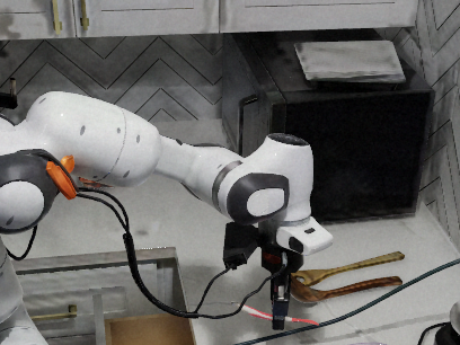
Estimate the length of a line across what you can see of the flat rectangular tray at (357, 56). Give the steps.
Physical span ≈ 22.6 cm
Edges: (301, 65), (401, 65)
Apparent span = 401 - 301 = 100 px
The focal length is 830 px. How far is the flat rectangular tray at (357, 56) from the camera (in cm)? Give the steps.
Depth = focal length * physical span / apparent span = 830 * 22.6 / 100 = 187.6 cm
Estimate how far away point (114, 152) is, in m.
1.117
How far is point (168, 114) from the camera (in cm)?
238.0
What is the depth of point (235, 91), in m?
2.097
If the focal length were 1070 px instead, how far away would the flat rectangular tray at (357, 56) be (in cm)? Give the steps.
Depth = focal length * physical span / apparent span = 1070 * 22.6 / 100 = 241.8 cm
